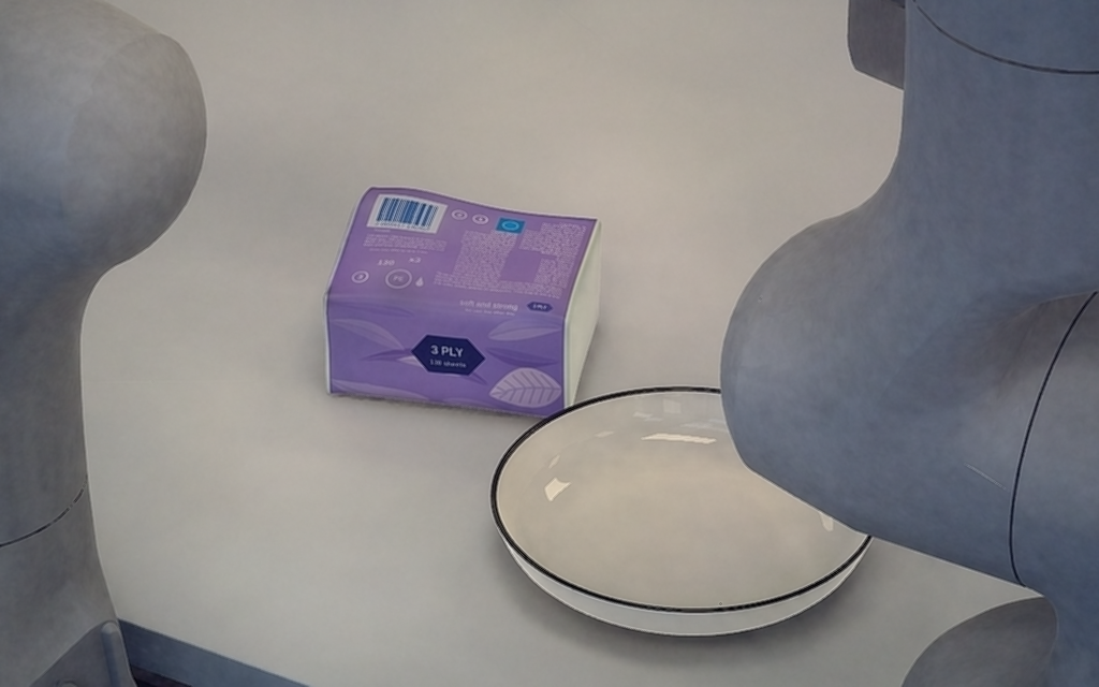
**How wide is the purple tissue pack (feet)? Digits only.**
0.5

